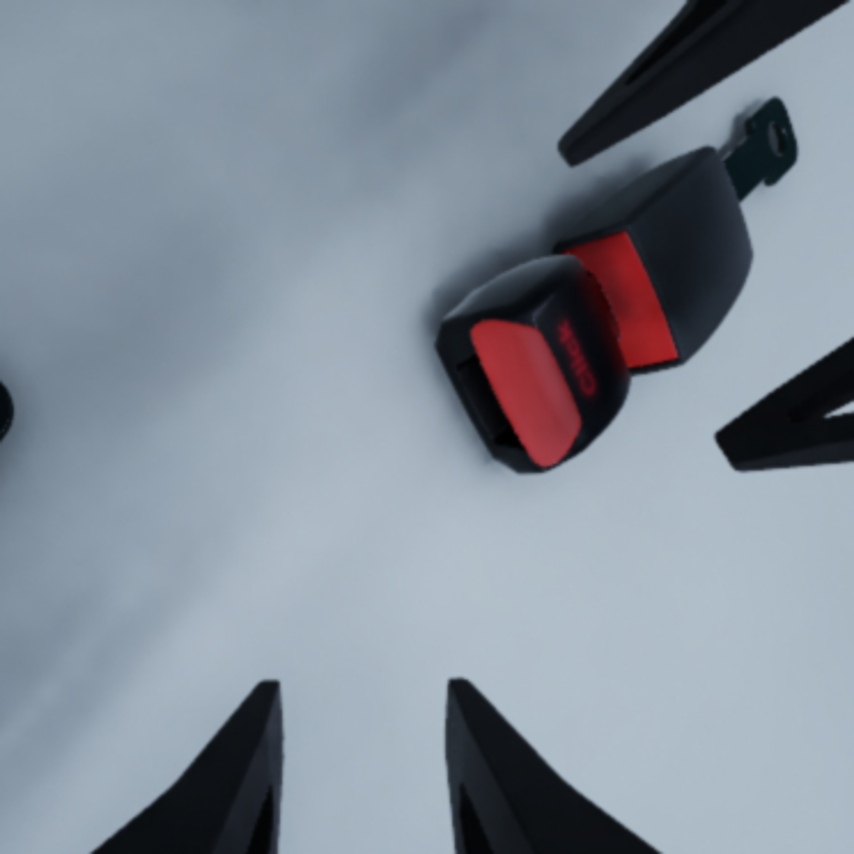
The black buckle extender at column 492, row 347 — how wide is it in reality (cm)? Return JSON.
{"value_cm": 5.1}
Along the viewing direction, how far away is the black seat belt buckle at column 657, row 244 (cm)? Return JSON.
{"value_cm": 20.6}
For this image, determine the depth of the black buckle extender at column 492, row 347. Answer in cm. Return JSON.
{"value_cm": 18.7}
Based on this photo, what's the distance between the black buckle extender at column 492, row 347 and the black seat belt buckle at column 657, row 244 (cm)? Return JSON.
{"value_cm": 6.4}
